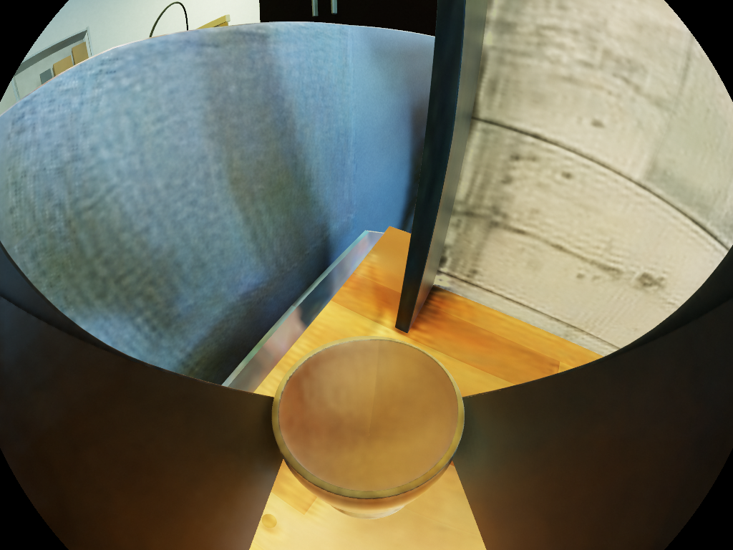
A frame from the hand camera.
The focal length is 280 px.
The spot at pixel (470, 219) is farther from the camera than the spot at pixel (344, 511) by seven centimetres.
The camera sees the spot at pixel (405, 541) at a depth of nine centimetres.
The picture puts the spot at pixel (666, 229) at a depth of eight centimetres.
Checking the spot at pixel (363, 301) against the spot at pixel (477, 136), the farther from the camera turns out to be the spot at pixel (363, 301).
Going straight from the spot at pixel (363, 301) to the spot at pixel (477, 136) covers twelve centimetres.
